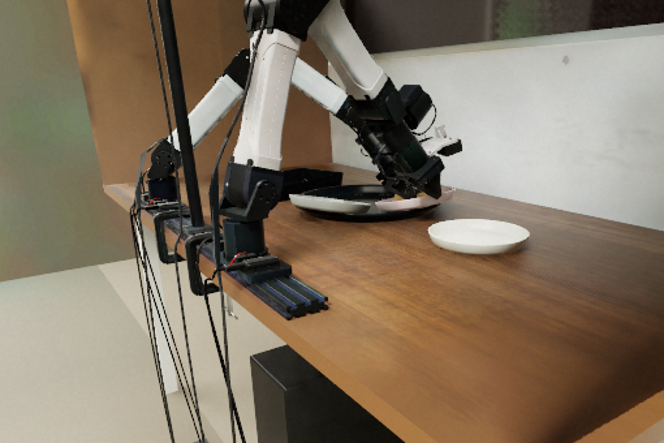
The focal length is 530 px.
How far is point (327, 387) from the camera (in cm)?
118.2
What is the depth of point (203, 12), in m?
1.68
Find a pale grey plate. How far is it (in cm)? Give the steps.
Position in the image: (309, 201)
Endpoints: (290, 200), (368, 209)
Apparent size = √((368 - 290)² + (209 - 200)²) = 79 px
Physical size ≈ 17.0 cm
Distance = focal length × physical size / apparent size = 530 × 17.0 / 79 = 114.1 cm
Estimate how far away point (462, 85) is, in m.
1.43
